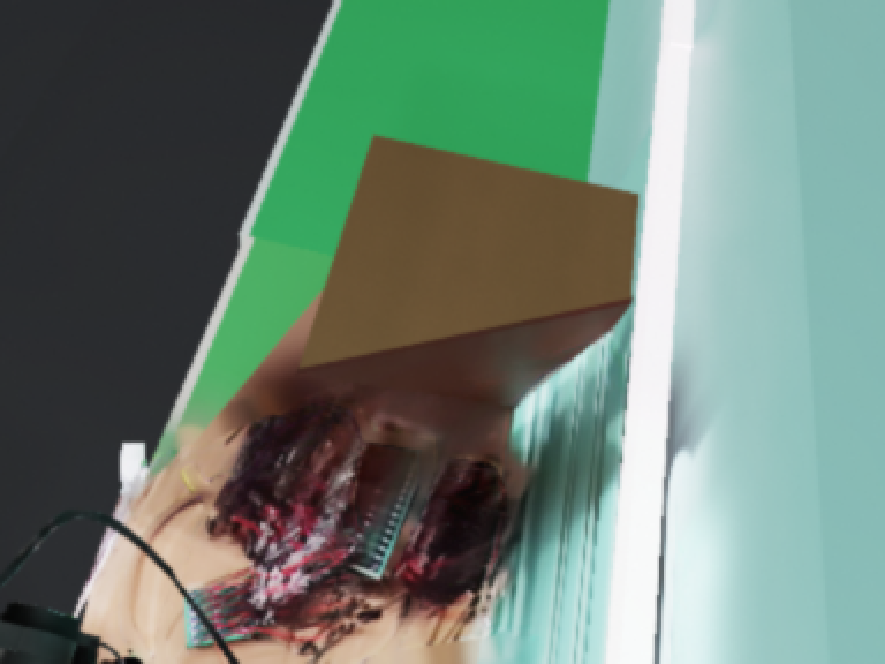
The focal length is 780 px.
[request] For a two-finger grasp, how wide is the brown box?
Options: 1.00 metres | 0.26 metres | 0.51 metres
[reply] 0.26 metres
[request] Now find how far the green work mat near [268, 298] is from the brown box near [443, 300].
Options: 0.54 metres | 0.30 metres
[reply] 0.30 metres
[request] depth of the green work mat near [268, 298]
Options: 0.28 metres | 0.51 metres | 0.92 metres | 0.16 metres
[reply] 0.92 metres
